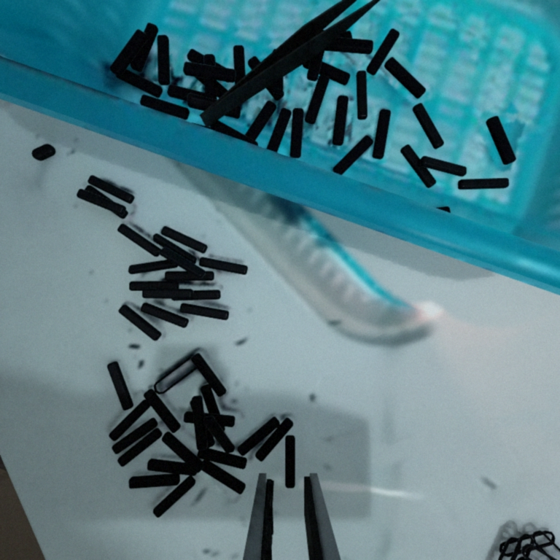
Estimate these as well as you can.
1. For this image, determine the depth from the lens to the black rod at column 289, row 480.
Depth: 131 millimeters.
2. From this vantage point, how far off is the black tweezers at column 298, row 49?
Estimated at 120 millimeters.
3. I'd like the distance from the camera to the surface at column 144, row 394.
Close to 133 millimeters.
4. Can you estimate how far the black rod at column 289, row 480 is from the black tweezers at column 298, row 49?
~212 millimeters
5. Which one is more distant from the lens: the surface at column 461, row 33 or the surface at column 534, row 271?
Probably the surface at column 461, row 33.
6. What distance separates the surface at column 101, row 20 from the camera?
It's about 128 millimeters away.
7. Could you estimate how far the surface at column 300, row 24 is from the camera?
The camera is 141 millimeters from the surface at column 300, row 24.
